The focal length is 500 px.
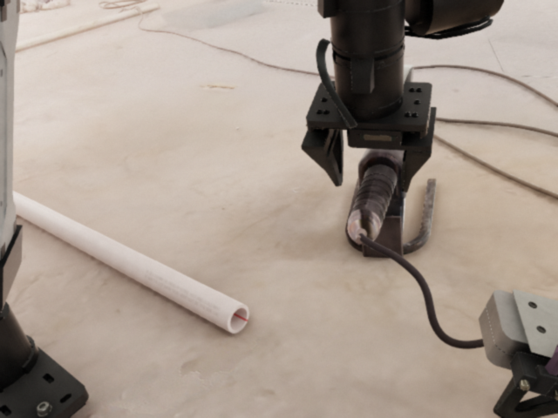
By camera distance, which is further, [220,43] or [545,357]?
[220,43]

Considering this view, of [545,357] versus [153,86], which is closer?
[545,357]

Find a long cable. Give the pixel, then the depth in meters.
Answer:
(483, 162), 0.731 meters

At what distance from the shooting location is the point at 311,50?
57.49 inches

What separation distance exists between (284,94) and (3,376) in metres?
0.86

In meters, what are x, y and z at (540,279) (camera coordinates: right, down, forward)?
(0.270, 0.073, 0.517)

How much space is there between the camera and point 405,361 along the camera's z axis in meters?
0.45

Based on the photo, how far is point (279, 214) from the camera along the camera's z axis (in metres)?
0.70

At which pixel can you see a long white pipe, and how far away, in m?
(92, 244), 0.656 m

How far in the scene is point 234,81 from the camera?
1.30 meters

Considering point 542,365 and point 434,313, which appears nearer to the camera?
point 542,365

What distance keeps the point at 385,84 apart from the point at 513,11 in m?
1.35

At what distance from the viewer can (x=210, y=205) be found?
75.5 centimetres

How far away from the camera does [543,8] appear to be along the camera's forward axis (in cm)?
147.3

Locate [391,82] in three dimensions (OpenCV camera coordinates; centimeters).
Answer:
(9.0, -10.1, 39.9)

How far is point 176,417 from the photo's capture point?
0.44 metres

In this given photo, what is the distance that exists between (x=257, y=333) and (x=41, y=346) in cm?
24.0

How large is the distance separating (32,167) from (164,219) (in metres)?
0.42

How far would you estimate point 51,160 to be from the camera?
1.01 metres
